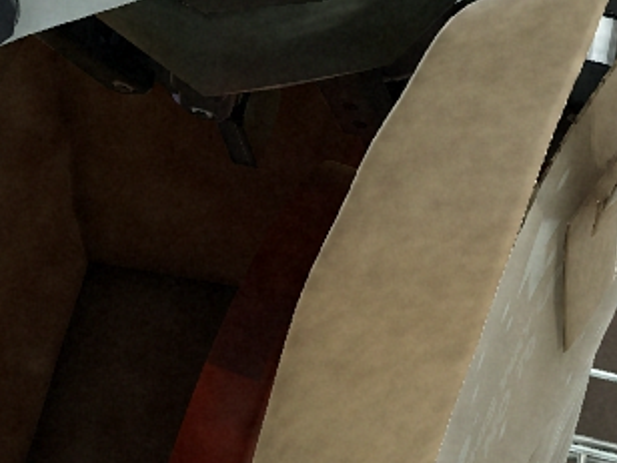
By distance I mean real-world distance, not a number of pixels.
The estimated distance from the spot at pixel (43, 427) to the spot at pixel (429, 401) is 403 millimeters.
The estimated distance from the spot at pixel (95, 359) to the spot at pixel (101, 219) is 52 millimeters.
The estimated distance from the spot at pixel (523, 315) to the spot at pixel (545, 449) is 72 millimeters.
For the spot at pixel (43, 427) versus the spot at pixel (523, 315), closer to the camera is the spot at pixel (523, 315).
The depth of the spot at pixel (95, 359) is 531 millimeters.
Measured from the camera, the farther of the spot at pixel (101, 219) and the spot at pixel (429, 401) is the spot at pixel (101, 219).
